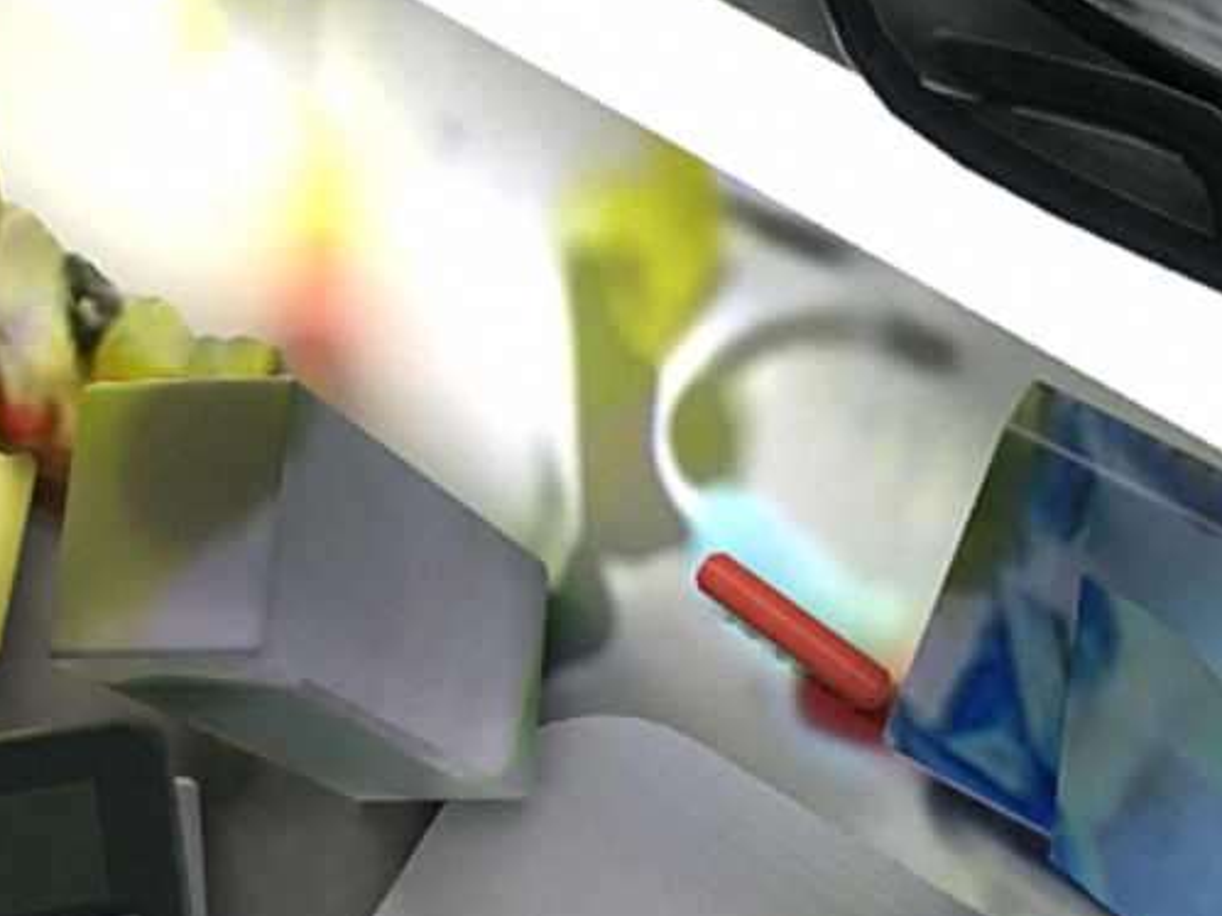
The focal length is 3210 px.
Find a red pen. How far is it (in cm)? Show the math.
Position in the image: (838, 669)
Edges: (702, 563), (884, 695)
Apparent size = sqrt((884 - 702)^2 + (695 - 563)^2) = 225 px
Actual size: about 4.9 cm
Distance = focal length * actual size / apparent size = 3210 * 4.9 / 225 = 69.9 cm
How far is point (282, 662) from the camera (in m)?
0.56
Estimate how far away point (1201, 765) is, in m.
0.60
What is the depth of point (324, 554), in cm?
58.4
